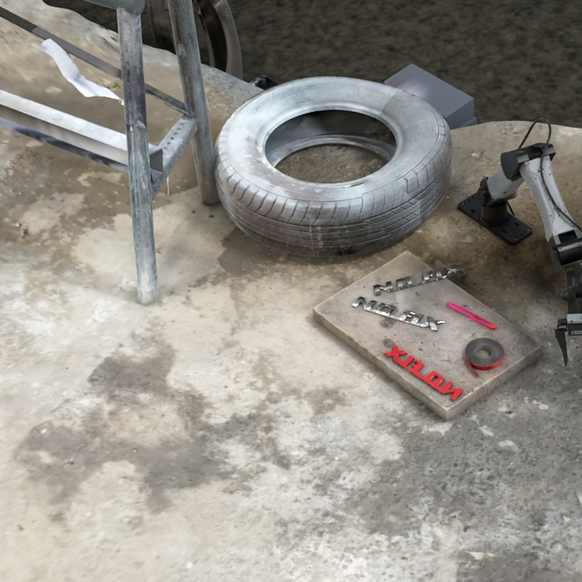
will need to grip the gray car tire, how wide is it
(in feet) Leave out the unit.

1.9

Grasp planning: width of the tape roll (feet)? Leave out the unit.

0.3

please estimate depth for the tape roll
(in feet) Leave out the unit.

14.1

